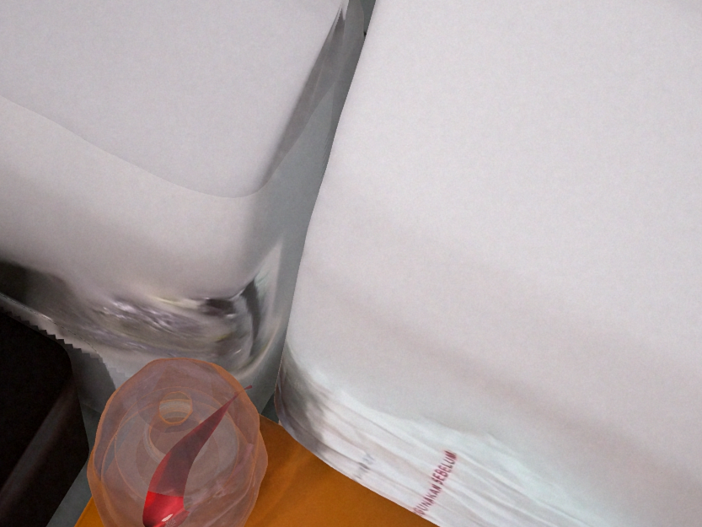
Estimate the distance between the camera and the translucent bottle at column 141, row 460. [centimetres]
101.5

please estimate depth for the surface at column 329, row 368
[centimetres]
103.6

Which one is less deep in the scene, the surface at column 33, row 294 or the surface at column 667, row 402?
surface at column 667, row 402

